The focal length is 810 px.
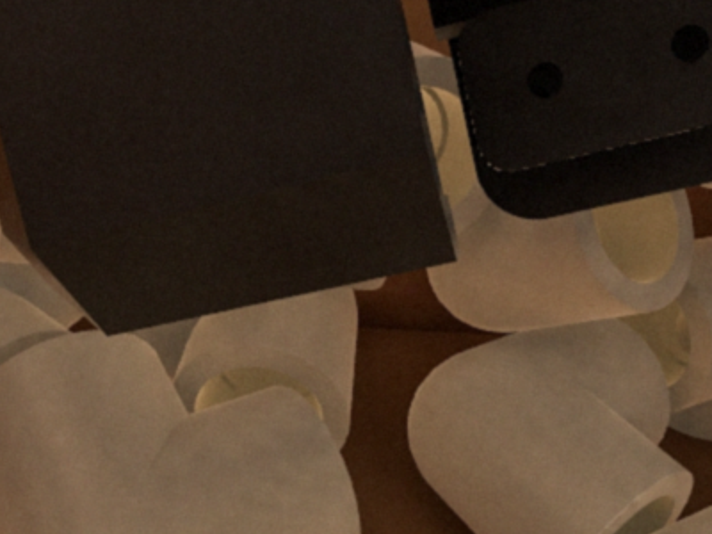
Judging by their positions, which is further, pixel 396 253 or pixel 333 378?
pixel 333 378

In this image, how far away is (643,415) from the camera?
0.501ft

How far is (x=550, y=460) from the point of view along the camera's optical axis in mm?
130

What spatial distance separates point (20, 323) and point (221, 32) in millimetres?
89

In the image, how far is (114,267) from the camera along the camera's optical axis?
6.8 cm

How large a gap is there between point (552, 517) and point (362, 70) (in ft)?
0.297

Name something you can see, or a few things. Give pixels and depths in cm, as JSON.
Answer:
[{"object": "pipe elbow", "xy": [150, 513], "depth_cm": 10.7}]

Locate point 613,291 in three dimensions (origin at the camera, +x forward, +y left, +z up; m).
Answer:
(0.134, -0.042, -0.004)

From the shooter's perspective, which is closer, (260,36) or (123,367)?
(260,36)

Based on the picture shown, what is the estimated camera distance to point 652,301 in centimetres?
13.9

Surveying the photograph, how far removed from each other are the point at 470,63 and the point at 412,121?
0.015 meters

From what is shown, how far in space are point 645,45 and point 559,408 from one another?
80 mm

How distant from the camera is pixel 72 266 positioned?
0.068 meters

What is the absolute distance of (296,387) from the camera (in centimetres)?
16.7

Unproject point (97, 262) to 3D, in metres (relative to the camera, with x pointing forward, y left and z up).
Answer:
(0.068, 0.022, 0.000)

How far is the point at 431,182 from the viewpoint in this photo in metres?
0.063

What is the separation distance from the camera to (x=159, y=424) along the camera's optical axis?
11.9 centimetres

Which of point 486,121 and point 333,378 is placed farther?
point 333,378
